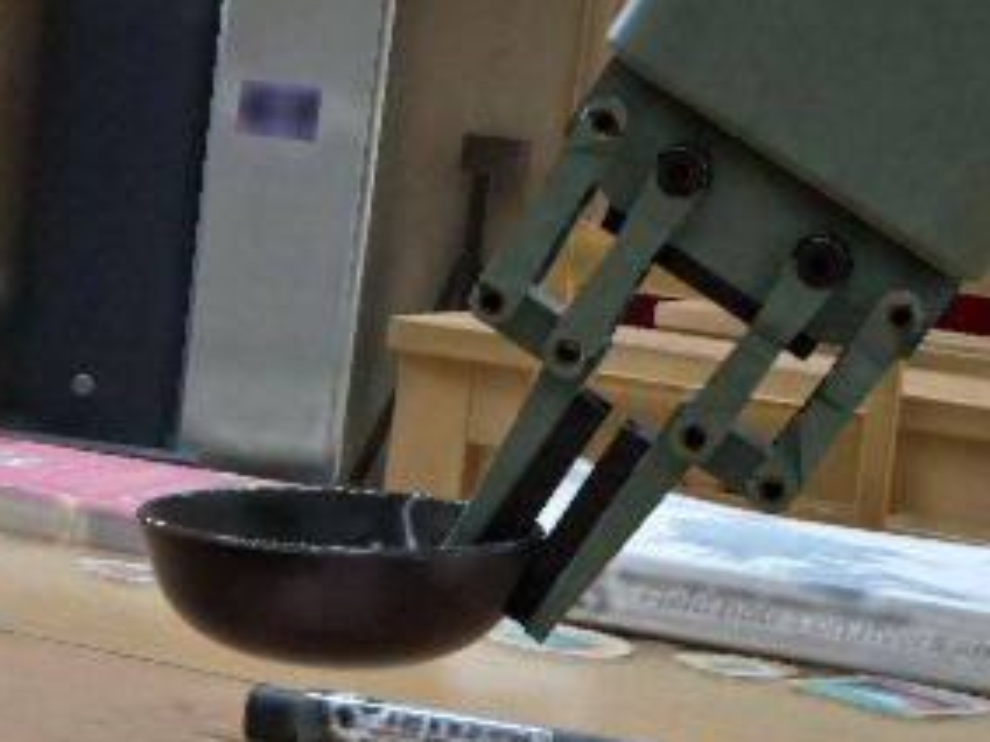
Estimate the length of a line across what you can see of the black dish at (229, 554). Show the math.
Physical size: about 7.8 cm
Edges: (158, 579), (516, 579)
Apparent size = 516 - 158 = 358 px
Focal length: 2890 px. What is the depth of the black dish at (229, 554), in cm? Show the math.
Distance = focal length * physical size / apparent size = 2890 * 7.8 / 358 = 63.0 cm
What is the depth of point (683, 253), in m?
0.621
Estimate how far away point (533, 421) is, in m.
0.629
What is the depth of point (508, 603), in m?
0.632
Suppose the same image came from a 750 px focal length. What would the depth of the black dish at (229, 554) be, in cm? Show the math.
Distance = focal length * physical size / apparent size = 750 * 7.8 / 358 = 16.3 cm
